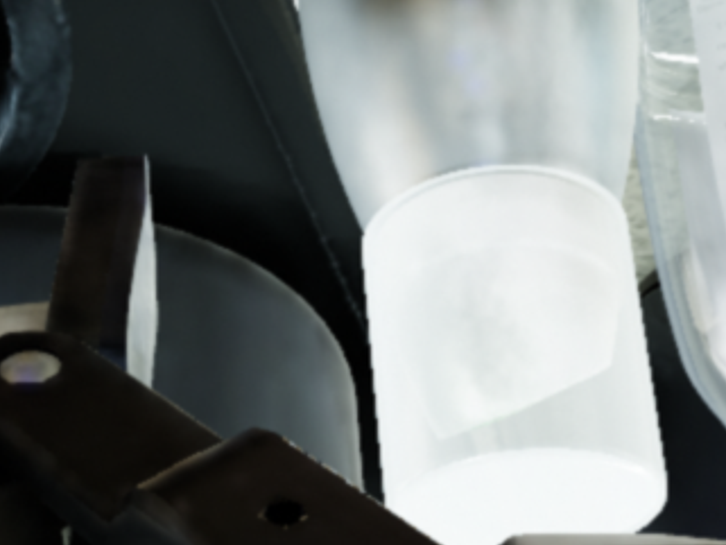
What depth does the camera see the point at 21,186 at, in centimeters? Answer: 39.7 cm
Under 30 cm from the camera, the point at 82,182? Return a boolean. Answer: true
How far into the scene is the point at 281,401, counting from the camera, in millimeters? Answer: 373 mm
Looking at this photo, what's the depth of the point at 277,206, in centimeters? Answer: 41.0 cm
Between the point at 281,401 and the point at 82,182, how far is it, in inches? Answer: 9.0 in
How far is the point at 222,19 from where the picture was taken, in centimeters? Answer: 33.4 cm
